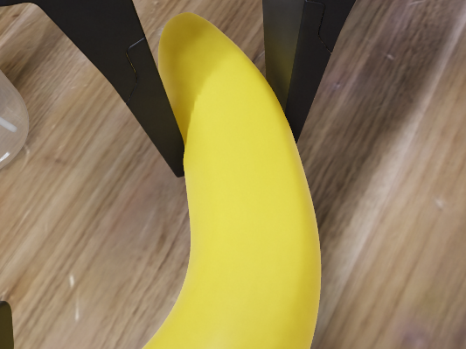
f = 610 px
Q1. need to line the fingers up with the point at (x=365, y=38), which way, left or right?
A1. right

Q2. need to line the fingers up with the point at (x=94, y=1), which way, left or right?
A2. left

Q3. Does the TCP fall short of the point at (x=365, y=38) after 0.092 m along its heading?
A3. yep

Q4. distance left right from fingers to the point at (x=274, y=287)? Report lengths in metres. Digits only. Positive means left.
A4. -0.006

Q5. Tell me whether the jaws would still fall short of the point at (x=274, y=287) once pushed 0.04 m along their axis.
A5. nope

